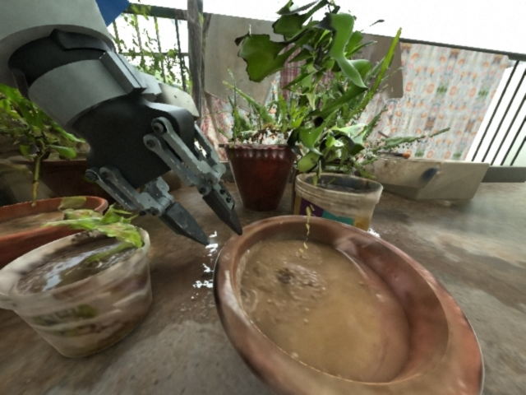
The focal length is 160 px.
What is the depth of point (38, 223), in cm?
29.1
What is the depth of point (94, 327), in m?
0.193
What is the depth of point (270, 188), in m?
0.584
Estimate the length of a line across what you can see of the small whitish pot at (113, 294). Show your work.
Physical size ≈ 17.2 cm
Edge pixels: (50, 242), (138, 323)
Size in the image = √((138 − 50)² + (323 − 242)²) = 120 px
